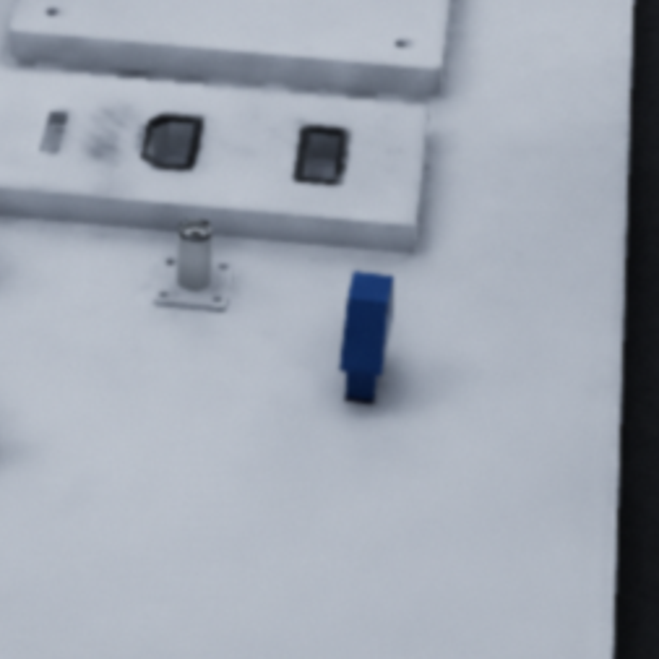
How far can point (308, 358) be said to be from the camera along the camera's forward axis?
2.498 feet

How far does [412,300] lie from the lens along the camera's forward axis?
30.68 inches

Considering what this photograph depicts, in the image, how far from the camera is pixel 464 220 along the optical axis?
31.68 inches

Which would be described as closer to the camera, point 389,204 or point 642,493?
point 642,493

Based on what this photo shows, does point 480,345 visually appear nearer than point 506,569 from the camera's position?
No

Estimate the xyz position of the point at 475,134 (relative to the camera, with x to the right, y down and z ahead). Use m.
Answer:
(0.037, -0.049, 0.833)

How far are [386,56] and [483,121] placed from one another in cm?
3.0

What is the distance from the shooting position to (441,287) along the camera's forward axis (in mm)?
784

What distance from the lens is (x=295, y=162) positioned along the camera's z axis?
2.641 ft

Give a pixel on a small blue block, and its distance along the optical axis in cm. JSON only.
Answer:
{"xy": [365, 350], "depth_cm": 74.0}

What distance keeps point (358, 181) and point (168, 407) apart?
0.088m

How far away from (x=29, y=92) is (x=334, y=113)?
0.249 ft

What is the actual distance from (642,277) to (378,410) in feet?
0.292

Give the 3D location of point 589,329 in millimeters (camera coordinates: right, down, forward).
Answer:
(61, 0, 774)

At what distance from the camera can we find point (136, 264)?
785mm

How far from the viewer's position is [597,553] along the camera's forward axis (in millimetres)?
715

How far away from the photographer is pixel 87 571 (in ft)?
2.308

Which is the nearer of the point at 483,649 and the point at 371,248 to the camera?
the point at 483,649
